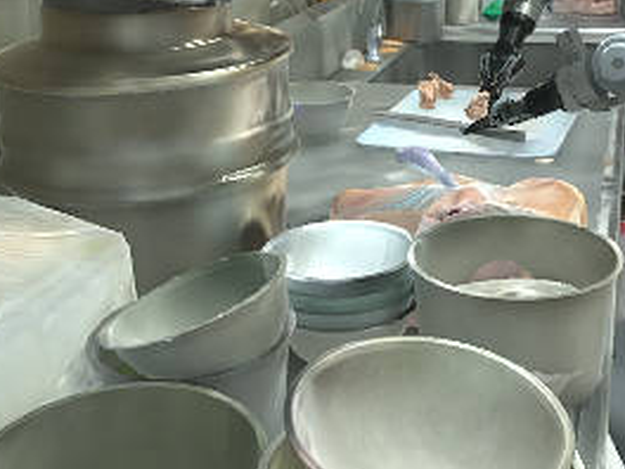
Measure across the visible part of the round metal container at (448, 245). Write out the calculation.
Real size ≈ 17.7 cm
Edges: (414, 283), (608, 323)
Size in pixels = sqrt((608 - 414)^2 + (323 - 283)^2) = 198 px
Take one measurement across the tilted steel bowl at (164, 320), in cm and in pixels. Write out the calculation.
Real size ≈ 13.9 cm
Edges: (120, 356), (286, 289)
Size in pixels = sqrt((286 - 120)^2 + (356 - 289)^2) = 179 px
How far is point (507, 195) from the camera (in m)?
1.027
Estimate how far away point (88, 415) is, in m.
0.677
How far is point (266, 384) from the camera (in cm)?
75.7
